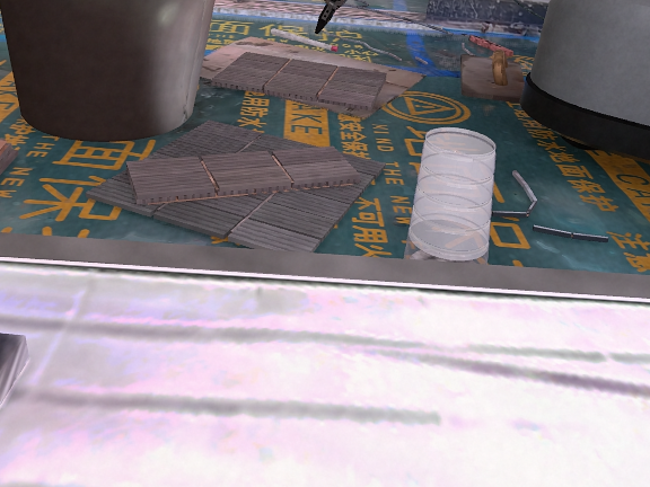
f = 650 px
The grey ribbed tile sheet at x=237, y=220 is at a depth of 76.4 centimetres.
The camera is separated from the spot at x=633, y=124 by 90.9 centimetres.
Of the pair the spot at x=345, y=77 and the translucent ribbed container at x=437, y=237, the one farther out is the spot at x=345, y=77.
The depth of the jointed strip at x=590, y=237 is 81.2 centimetres.
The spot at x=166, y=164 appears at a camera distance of 84.3 centimetres.
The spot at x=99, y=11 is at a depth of 81.7 centimetres.
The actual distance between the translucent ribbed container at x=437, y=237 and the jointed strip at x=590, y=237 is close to 26.7 centimetres.
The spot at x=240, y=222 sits 76.0 centimetres from the camera.
